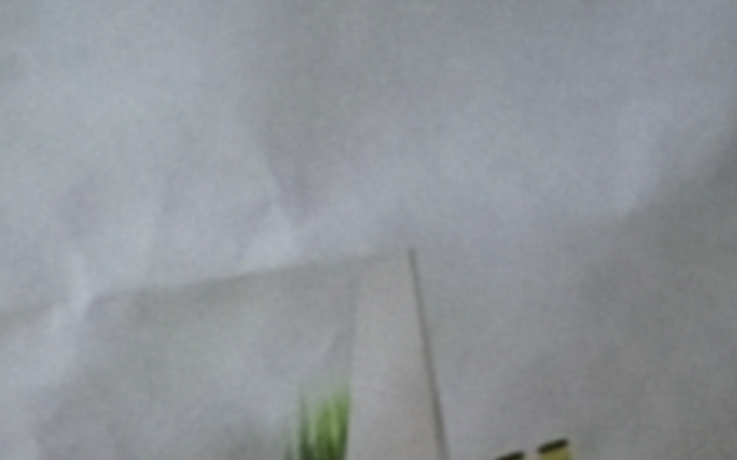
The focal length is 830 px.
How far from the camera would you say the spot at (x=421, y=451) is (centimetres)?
approx. 14.6 cm
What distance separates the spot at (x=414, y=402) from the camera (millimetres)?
approx. 168 mm
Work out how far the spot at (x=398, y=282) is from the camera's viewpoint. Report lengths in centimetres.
approx. 26.0 cm
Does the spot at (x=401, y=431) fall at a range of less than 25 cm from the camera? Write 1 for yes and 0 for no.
1
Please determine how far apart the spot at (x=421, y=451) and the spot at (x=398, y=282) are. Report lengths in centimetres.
approx. 11.6 cm
